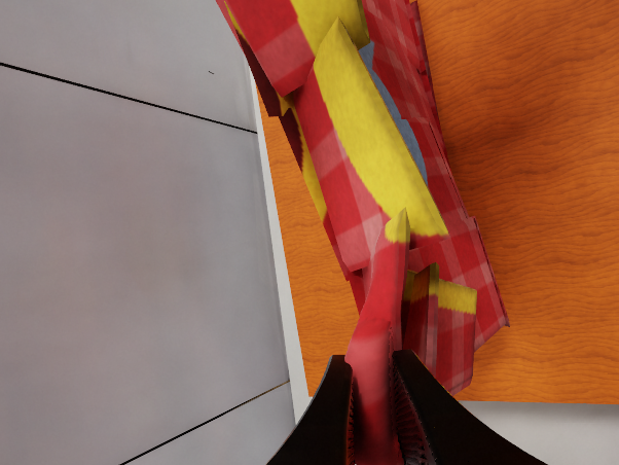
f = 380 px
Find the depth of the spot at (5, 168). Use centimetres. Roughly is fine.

~42 centimetres.

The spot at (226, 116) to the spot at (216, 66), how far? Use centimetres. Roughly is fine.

~8 centimetres.

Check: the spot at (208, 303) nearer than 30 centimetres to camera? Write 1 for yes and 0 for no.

0

